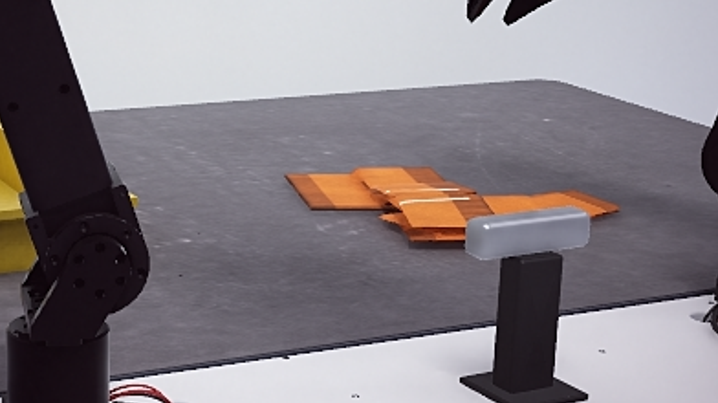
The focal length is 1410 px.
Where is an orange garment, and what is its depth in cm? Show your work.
Location: (420, 209)
Edge pixels: (305, 204), (615, 204)
Size in the image = 615 - 305 = 310 px
True size ~ 30.3 cm
Depth = focal length * true size / size in the image = 1410 * 30.3 / 310 = 137.8 cm
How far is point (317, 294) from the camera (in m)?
1.119
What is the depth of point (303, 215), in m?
1.341
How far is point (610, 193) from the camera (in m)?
1.453
